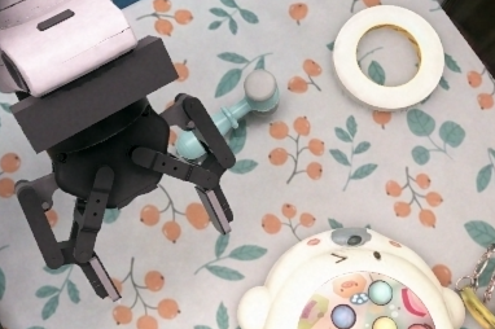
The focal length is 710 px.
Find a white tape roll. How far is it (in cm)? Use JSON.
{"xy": [347, 42], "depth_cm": 82.4}
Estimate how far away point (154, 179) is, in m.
0.485
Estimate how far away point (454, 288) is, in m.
0.753
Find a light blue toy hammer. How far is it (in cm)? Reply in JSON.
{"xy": [257, 97], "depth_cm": 72.6}
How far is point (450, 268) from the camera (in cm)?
76.0
